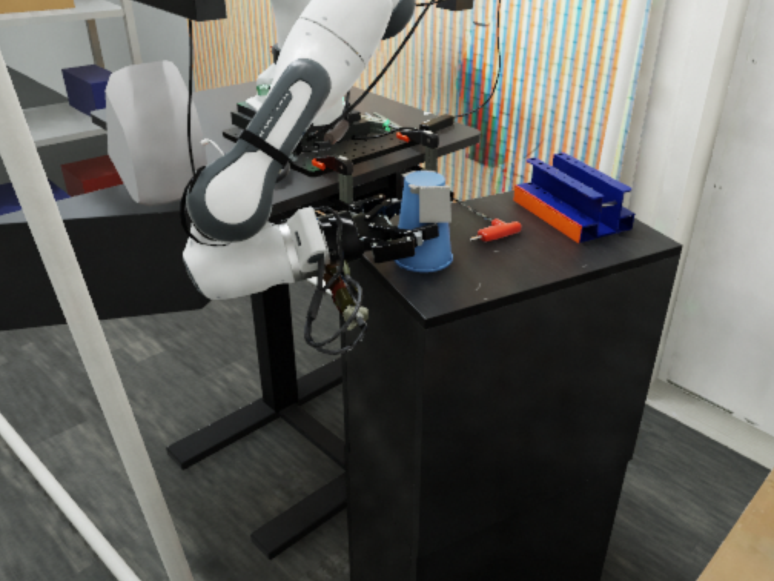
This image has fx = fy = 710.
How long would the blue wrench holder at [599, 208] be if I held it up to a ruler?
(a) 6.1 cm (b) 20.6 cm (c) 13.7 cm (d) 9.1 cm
(b)
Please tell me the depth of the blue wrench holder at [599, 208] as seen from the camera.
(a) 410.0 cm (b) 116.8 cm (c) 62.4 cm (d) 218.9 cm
(b)
